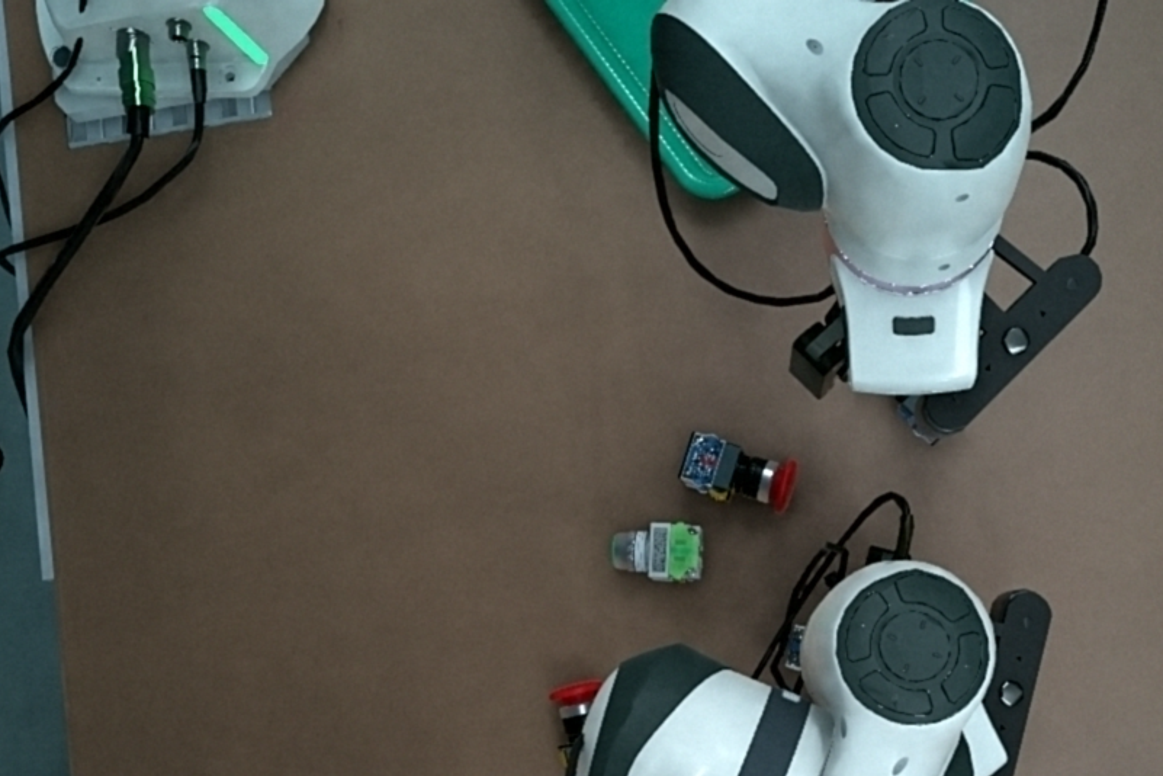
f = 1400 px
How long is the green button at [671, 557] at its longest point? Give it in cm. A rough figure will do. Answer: 6
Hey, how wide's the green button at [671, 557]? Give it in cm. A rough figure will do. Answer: 4
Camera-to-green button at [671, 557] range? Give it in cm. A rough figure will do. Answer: 98
